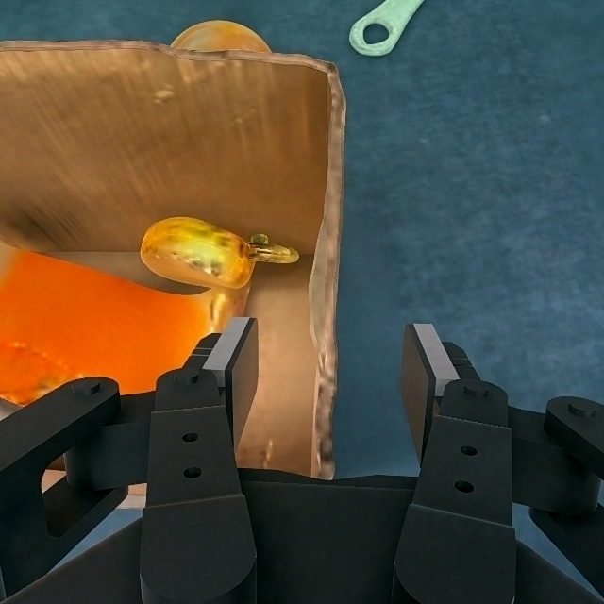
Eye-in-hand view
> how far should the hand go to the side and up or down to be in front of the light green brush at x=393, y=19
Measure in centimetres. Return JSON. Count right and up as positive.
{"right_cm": 3.6, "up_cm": 12.3}
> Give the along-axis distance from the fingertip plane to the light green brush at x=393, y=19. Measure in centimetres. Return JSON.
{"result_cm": 27.0}
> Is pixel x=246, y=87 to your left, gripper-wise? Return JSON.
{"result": true}
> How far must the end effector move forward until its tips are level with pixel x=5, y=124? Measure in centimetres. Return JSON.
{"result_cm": 7.5}
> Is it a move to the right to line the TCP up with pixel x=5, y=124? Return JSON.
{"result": false}
